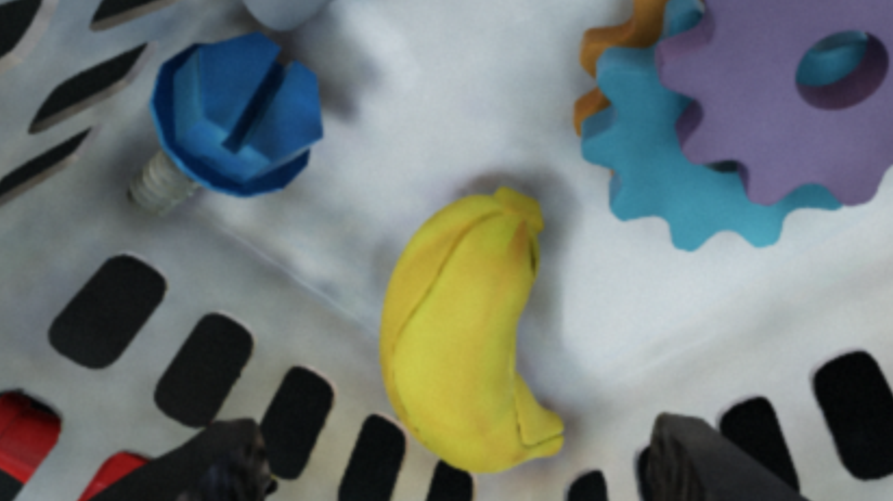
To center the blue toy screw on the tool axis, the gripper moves forty-two millimetres to the left and forty-five millimetres up.
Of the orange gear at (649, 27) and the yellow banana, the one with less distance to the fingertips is the yellow banana.
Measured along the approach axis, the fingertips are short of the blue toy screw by twenty-eight millimetres.
